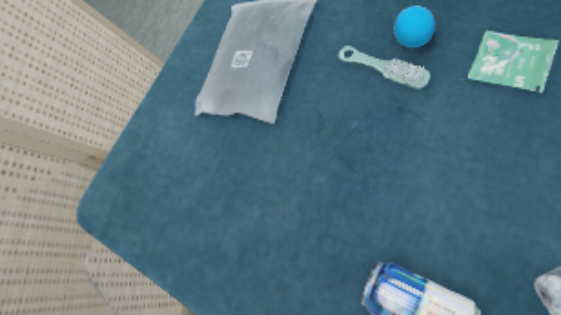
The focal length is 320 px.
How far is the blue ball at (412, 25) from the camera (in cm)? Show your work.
True span ~ 6.0 cm
Edges: (400, 13), (428, 40)
Span in the image = sqrt((428 - 400)**2 + (40 - 13)**2) = 39 px
Distance from the camera = focal length * true span / span in the image = 320 * 6.0 / 39 = 49.2 cm
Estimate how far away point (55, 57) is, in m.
0.961
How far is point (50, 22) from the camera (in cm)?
96.9
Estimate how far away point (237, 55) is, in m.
0.651
